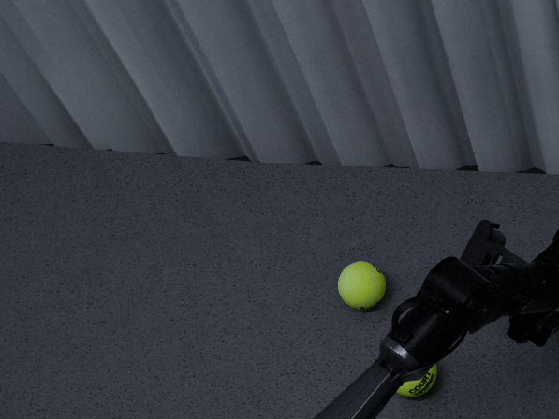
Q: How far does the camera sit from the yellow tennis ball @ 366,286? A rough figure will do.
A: Maybe 5 ft.
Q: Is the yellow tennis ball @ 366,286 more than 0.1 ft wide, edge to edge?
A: yes
